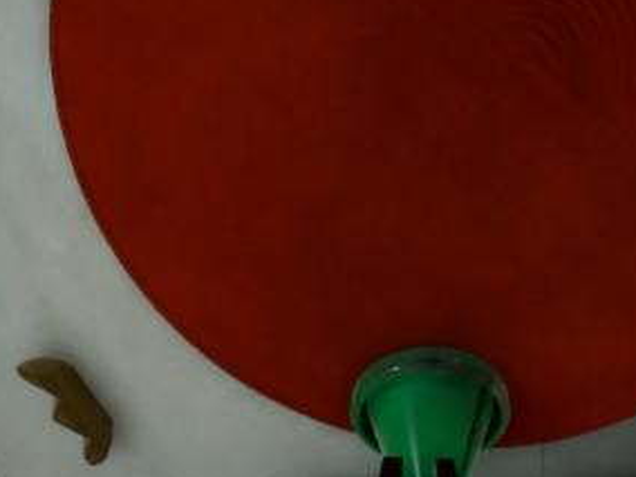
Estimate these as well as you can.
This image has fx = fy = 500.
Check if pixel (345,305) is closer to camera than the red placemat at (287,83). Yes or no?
No

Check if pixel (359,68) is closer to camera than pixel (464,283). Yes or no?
Yes

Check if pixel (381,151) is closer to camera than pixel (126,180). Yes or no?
Yes

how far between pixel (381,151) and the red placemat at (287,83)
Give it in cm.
4.0 centimetres

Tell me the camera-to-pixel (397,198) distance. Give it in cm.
17.7 centimetres

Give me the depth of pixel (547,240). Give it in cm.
17.3 centimetres

